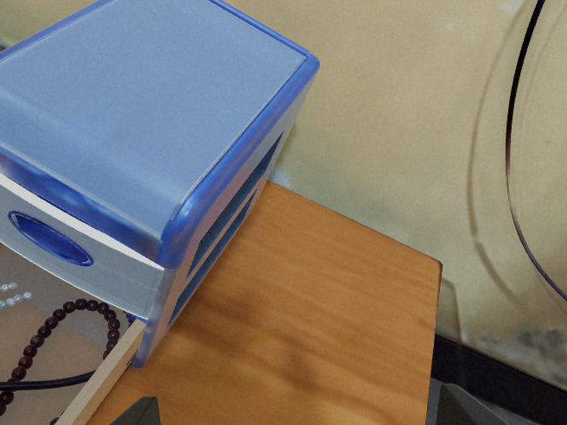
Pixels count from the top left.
Looking at this photo, what's the depth of the white beaded strand at [2, 306]? (Unit: centimetres) Reply in plain English. Answer: Along the camera's viewing axis, the white beaded strand at [2, 306] is 34 cm out.
Can you tell how far the spot at pixel [422, 417] is from the camera? (Unit: centimetres) Reply in plain English. Answer: In camera coordinates, the spot at pixel [422, 417] has a depth of 41 cm.
So which is further, the spot at pixel [249, 132] or the dark cable at [531, 27]? Reply in plain English. Answer: Given the spot at pixel [249, 132] and the dark cable at [531, 27], the farther one from the lens is the dark cable at [531, 27].
Please compare the spot at pixel [103, 422] and the spot at pixel [302, 307] and say which is nearer to the camera. Reply in plain English. Answer: Checking the spot at pixel [103, 422] against the spot at pixel [302, 307], the one with less depth is the spot at pixel [103, 422].
Say the depth of the spot at pixel [516, 225]. (Unit: centimetres) Reply in plain English. Answer: The spot at pixel [516, 225] sits 47 cm from the camera.
I'd like to know which is nearer the camera: the spot at pixel [236, 412] or the spot at pixel [253, 194]. Reply in plain English. Answer: Of the spot at pixel [253, 194] and the spot at pixel [236, 412], the one nearer the lens is the spot at pixel [236, 412].
How far is the white beaded strand at [2, 306] to the dark cable at [531, 27]? (Unit: centimetres) Reply in plain English. Answer: Between the white beaded strand at [2, 306] and the dark cable at [531, 27], the distance is 39 cm.
